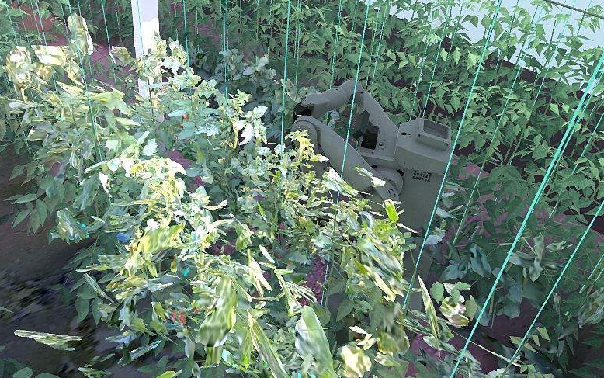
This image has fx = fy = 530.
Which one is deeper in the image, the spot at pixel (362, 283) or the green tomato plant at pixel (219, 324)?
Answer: The spot at pixel (362, 283).
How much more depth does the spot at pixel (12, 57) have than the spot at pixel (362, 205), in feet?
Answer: Roughly 1.5 feet.
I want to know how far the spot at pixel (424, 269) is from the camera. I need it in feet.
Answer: Roughly 8.8 feet.
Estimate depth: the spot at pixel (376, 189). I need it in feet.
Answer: Roughly 7.1 feet.
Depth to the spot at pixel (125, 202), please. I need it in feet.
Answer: Roughly 7.2 feet.
